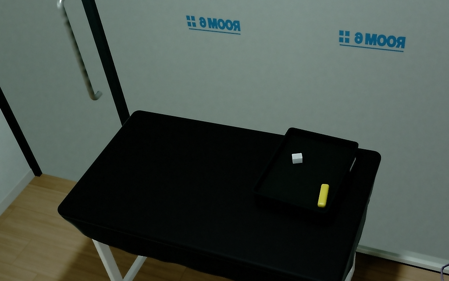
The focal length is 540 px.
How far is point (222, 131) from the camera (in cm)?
249.2
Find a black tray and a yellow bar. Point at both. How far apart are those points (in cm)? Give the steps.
Black tray: at (300, 192), depth ≈ 207.3 cm
Yellow bar: at (323, 193), depth ≈ 202.5 cm
Offset across the image ≈ 8.1 cm
Depth offset = 207.3 - 202.5 = 4.8 cm
Total distance = √(offset across the image² + depth offset²) = √(8.1² + 4.8²) = 9.4 cm
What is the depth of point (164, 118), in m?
2.619
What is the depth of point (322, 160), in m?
2.189
